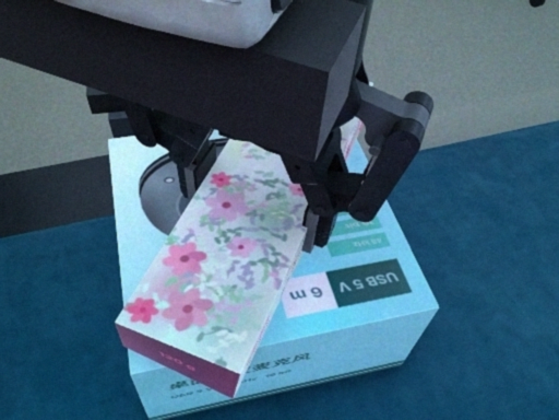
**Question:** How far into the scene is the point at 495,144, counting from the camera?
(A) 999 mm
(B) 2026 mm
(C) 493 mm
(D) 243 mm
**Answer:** C

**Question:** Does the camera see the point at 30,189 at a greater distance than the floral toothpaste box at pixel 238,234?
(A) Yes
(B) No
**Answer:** A

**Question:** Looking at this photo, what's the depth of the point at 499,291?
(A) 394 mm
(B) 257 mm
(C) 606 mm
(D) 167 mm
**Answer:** A

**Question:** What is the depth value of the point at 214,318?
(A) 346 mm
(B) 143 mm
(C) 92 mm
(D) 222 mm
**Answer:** D

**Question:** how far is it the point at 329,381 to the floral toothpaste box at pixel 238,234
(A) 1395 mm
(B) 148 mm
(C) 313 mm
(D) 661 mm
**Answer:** B

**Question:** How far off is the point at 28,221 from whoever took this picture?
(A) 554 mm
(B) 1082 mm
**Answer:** B

